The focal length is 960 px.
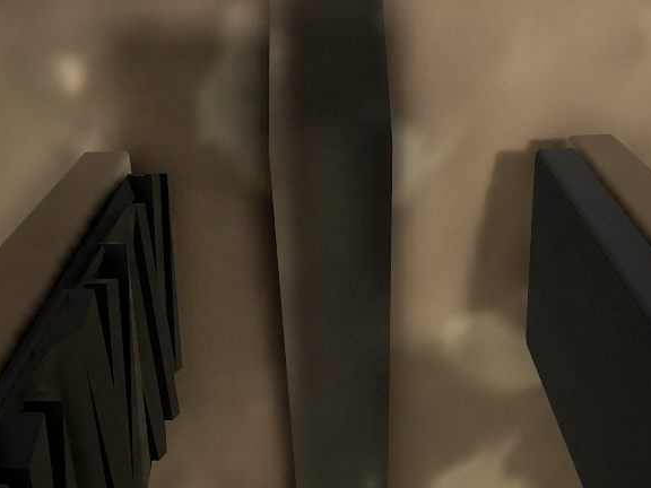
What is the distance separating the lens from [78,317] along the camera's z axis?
56 mm

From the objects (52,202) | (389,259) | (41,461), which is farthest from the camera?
(389,259)

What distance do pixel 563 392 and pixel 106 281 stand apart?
0.118 ft

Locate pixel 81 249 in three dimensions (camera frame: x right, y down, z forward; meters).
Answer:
(-0.017, 0.000, 0.066)

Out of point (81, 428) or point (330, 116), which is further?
point (330, 116)

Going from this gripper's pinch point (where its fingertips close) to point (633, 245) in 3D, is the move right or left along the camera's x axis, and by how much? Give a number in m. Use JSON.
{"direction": "right", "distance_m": 0.017}

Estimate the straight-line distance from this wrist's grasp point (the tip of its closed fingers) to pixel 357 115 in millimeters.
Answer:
13

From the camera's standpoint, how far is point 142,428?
69mm

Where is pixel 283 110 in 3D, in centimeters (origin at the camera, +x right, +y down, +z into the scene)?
(-0.4, -1.2, 8.7)

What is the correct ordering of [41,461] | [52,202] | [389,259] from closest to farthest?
[41,461] < [52,202] < [389,259]

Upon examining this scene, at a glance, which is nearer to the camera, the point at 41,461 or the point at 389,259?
the point at 41,461

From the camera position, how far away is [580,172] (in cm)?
7.4

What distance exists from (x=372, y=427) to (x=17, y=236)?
49 mm

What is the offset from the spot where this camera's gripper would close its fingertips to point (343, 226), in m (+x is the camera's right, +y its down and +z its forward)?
(-0.001, -0.003, 0.006)

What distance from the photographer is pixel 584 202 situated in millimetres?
68

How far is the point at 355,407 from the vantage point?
10.1 centimetres

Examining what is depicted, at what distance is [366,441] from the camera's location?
0.102 metres

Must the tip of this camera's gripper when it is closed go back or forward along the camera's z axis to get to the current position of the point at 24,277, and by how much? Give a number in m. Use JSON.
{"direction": "back", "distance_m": 0.026}

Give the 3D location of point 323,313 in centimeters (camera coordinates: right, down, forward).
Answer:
(0.0, 0.7, 9.6)

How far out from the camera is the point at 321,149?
8.8cm

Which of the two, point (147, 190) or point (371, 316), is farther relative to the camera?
point (371, 316)

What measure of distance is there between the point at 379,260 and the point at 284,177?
0.012 metres

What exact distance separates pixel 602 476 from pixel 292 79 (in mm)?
43

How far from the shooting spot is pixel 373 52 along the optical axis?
8.4 centimetres

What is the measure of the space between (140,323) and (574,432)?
1.30 inches

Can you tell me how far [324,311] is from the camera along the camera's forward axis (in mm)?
96
